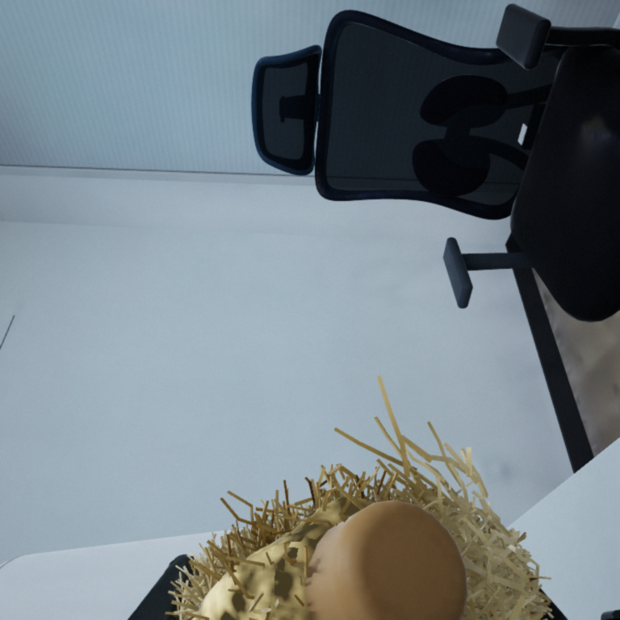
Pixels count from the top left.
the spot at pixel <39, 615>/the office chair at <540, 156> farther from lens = The office chair at <540, 156>
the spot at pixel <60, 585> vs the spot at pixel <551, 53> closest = The spot at pixel <60, 585>
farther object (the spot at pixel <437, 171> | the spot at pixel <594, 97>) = The spot at pixel <437, 171>
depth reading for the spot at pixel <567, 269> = 1.23 m
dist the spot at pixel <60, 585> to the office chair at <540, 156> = 1.48 m
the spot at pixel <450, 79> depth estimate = 1.34 m
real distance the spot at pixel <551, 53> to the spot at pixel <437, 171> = 0.39 m
